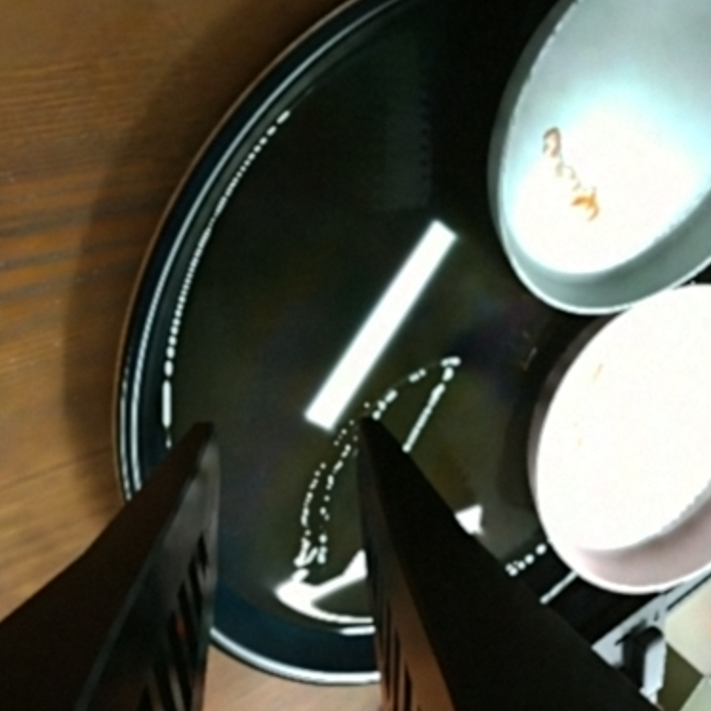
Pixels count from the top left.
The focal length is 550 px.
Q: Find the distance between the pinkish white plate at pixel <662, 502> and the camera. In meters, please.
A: Around 0.400 m.
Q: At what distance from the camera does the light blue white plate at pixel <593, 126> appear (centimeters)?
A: That's 25.2 cm.
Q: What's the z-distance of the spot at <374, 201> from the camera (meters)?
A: Maybe 0.219 m.
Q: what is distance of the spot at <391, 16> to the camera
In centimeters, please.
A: Close to 17.7 cm.
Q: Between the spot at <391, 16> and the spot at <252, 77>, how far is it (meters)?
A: Estimated: 0.055 m.
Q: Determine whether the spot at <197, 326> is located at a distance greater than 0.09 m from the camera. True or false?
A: True
